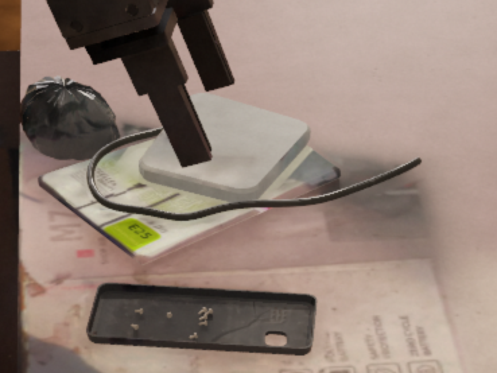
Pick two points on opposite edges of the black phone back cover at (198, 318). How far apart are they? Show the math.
Real size ≈ 12.2 cm
Edges: (90, 312), (314, 325)
Size in pixels = √((314 − 90)² + (325 − 312)²) = 224 px
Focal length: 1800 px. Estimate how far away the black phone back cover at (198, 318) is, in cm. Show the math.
Depth = focal length × real size ÷ size in pixels = 1800 × 12.2 ÷ 224 = 98.0 cm
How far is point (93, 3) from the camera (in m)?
0.785
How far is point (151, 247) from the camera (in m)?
1.015
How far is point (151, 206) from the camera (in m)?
1.048
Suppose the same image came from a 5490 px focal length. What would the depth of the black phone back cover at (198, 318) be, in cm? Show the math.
Depth = focal length × real size ÷ size in pixels = 5490 × 12.2 ÷ 224 = 299.0 cm
